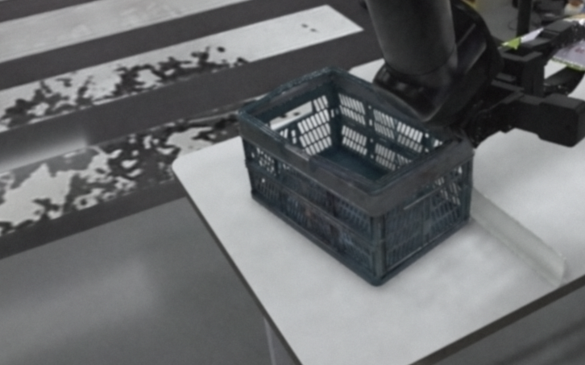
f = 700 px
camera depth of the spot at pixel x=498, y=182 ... 44 inches
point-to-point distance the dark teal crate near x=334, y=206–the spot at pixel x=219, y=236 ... 8 inches
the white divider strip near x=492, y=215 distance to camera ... 40 inches
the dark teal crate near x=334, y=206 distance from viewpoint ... 38 inches
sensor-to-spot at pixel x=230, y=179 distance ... 47 inches
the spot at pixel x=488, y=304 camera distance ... 36 inches
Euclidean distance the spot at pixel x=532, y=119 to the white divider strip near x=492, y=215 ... 10 inches
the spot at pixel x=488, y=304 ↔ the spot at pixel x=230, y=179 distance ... 19 inches
